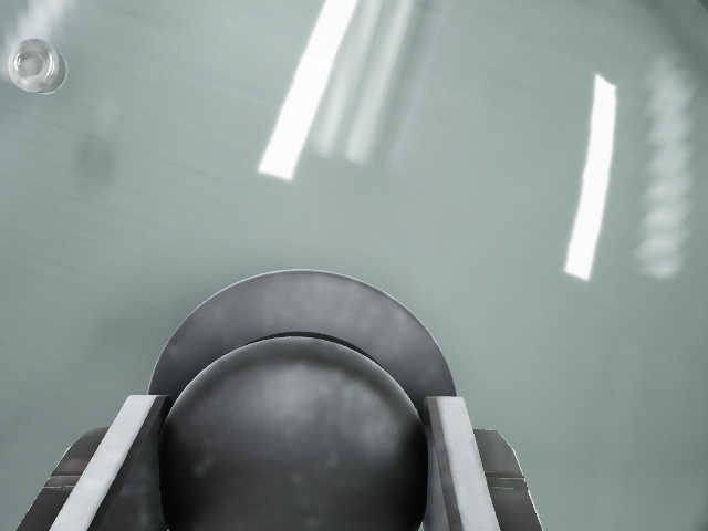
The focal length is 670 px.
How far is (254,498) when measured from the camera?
10.1cm

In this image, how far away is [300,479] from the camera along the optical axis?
0.100 m

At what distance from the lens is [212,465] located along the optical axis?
0.333ft

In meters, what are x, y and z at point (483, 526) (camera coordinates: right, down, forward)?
(0.016, 0.032, 0.084)

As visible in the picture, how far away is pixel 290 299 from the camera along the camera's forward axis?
4.78 inches

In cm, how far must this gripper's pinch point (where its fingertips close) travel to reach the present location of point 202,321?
2.7

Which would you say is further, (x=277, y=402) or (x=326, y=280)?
(x=326, y=280)

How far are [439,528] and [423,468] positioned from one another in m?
0.014

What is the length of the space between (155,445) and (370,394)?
3.5 centimetres

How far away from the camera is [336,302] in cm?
12.2

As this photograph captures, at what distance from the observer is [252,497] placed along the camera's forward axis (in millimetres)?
101

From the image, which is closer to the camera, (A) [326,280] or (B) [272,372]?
(B) [272,372]

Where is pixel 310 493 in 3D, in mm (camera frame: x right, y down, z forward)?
(-7, 34, 101)

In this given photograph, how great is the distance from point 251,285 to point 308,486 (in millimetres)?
39

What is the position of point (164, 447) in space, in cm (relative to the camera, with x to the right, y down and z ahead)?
(-3.0, 2.8, 10.5)

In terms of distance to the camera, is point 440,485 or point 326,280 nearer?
point 440,485

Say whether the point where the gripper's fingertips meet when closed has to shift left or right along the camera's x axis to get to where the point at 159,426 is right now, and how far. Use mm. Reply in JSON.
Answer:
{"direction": "left", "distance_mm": 21}

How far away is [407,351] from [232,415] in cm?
3.6

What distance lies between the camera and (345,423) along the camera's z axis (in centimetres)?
10.1

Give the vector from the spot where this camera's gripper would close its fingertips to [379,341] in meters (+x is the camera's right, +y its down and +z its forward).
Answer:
(0.015, -0.017, 0.000)

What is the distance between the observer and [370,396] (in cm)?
10.2

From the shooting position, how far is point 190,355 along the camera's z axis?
0.123m
